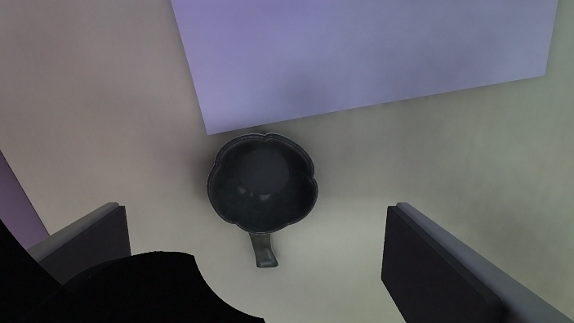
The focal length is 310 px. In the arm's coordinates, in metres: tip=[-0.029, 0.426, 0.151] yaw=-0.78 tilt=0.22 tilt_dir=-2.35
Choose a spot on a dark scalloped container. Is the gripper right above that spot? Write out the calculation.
Dark scalloped container: at (284, 195)
Where the gripper would land: (265, 145)
Offset right in the picture ≈ 0.013 m
Offset up in the picture ≈ -0.035 m
Picture right, in the arm's axes = (cos(yaw), sin(yaw)) = (cos(-0.78), sin(-0.78)) = (0.711, -0.703)
Picture up, in the arm's axes = (-sin(yaw), cos(yaw)) = (0.703, 0.711)
Move = offset right × picture right + offset up × picture up = 0.013 × (0.711, -0.703) + (-0.035) × (0.703, 0.711) = (-0.015, -0.034) m
Goal = tip + move = (-0.029, 0.426) + (-0.015, -0.034) = (-0.044, 0.392) m
Length of the move = √((-0.015)² + (-0.034)²) = 0.037 m
Lined up (within 0.02 m)? 0.037 ≥ 0.02, so no
